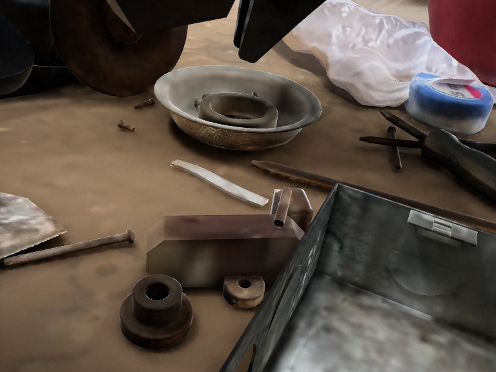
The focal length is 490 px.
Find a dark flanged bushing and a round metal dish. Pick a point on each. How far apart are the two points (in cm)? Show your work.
Dark flanged bushing: at (153, 297), depth ≈ 17.2 cm
Round metal dish: at (283, 92), depth ≈ 33.8 cm
Difference in the image plane ≈ 11.9 cm
Depth difference = 33.8 - 17.2 = 16.6 cm
Straight-line distance = √(difference in the image plane² + depth difference²) = √(11.9² + 16.6²) = 20.4 cm
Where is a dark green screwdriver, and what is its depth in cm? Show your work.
Pixel: (472, 161)
Edge pixels: (434, 164), (453, 135)
Span in the image = √((453 - 434)² + (164 - 135)²) = 35 px
Physical span ≈ 2.1 cm
Depth = focal length · physical span / span in the image = 490 · 2.1 / 35 = 29.4 cm
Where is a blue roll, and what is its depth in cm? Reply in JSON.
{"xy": [449, 102], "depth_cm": 34.6}
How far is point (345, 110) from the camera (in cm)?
36.9
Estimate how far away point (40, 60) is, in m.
0.322
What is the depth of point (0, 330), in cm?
16.2
